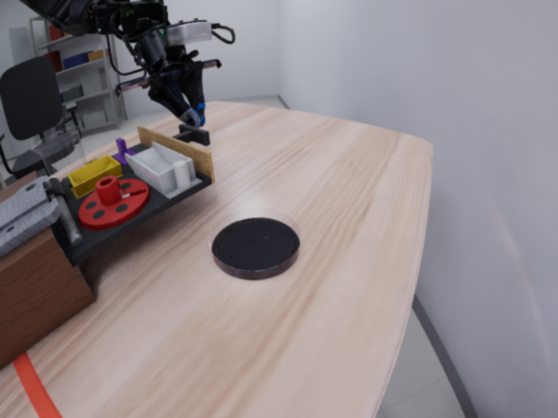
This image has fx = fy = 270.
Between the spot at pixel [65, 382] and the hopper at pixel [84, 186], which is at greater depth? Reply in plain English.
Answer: I'd go with the hopper at pixel [84, 186].
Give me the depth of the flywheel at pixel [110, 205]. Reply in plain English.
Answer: Somewhere near 21.7 cm.
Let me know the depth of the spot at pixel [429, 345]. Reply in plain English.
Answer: Maybe 84.5 cm.
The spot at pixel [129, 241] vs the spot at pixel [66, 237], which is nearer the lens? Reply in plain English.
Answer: The spot at pixel [66, 237] sits closer.
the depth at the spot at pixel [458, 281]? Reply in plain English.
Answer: It's roughly 73.2 cm from the lens.
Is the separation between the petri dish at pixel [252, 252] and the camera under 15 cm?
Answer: no
